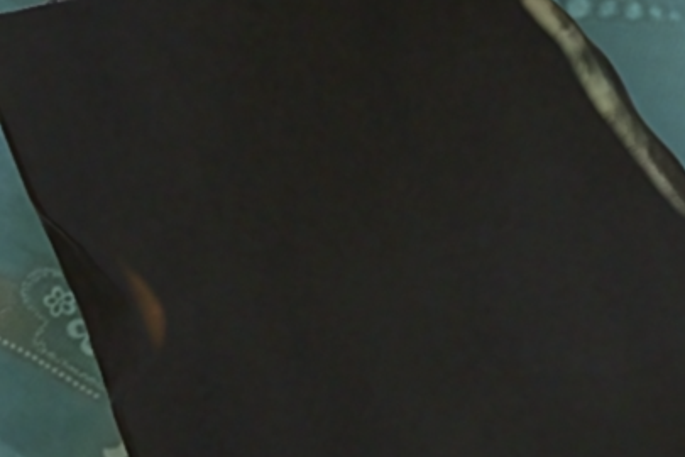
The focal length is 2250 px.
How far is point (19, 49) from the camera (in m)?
0.978
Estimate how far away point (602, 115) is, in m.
1.009
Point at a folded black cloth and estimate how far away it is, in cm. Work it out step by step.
Pixel: (379, 161)
Edges: (110, 399), (681, 164)
Size in the image = √((681 − 110)² + (399 − 164)²) = 617 px
True size ≈ 27.1 cm
Depth = focal length × true size / size in the image = 2250 × 27.1 / 617 = 98.8 cm
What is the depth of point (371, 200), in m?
0.993
